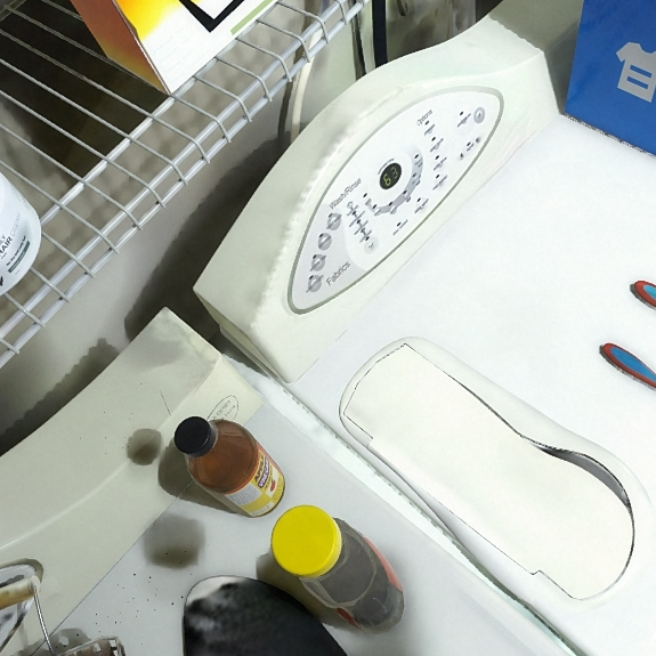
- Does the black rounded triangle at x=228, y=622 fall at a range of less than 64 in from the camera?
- yes
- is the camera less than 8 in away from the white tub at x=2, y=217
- no
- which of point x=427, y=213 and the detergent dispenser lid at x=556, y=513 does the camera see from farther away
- point x=427, y=213
